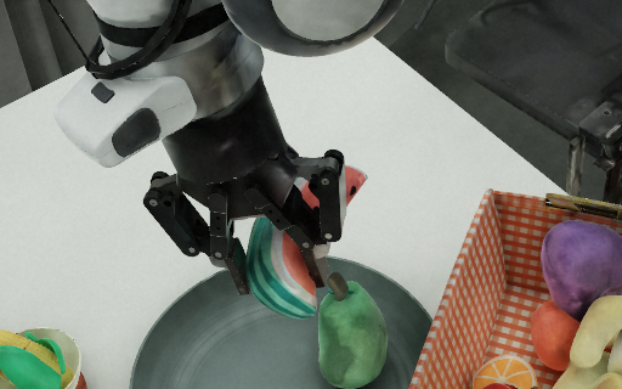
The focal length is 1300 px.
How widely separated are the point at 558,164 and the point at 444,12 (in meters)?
0.460

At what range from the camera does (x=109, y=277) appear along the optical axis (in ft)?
3.739

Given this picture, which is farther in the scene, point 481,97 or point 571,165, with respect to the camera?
point 481,97

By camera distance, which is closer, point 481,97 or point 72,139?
point 72,139

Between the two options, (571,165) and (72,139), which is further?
(571,165)

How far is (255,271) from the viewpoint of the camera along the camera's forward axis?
2.955ft

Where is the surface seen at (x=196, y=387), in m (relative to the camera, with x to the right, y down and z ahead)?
(-0.093, 0.155, 1.046)

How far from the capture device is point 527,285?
1.070m

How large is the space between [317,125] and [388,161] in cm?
8.4

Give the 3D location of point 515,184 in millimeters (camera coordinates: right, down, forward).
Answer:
(185, -9, 1174)

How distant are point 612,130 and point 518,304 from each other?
16.9 centimetres

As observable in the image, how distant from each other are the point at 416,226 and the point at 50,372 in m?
0.345

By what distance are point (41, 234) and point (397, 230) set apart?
0.324 m

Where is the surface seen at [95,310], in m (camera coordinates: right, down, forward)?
(-0.186, 0.100, 1.116)

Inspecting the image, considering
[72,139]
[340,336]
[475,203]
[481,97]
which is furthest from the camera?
[481,97]

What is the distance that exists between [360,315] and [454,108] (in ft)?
1.050

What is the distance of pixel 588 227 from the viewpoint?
3.221ft

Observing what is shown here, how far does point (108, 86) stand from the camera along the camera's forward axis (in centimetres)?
77.5

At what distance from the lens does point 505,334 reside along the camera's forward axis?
41.20 inches

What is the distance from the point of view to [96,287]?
113.3 centimetres

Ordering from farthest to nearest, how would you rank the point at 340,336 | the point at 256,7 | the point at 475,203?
the point at 475,203 → the point at 340,336 → the point at 256,7

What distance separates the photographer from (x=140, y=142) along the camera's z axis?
76.5cm

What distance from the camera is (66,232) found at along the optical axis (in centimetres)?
118.1
